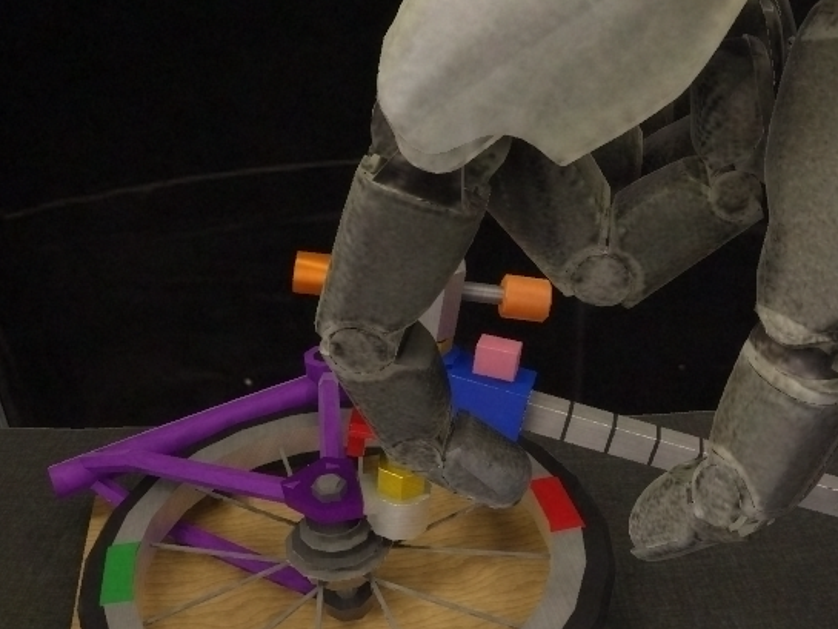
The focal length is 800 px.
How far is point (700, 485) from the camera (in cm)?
14.1
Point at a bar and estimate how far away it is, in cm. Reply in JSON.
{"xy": [575, 425], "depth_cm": 34.5}
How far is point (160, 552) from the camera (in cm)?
43.5
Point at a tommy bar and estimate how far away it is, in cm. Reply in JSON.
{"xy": [528, 303], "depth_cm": 33.3}
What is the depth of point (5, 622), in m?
0.384
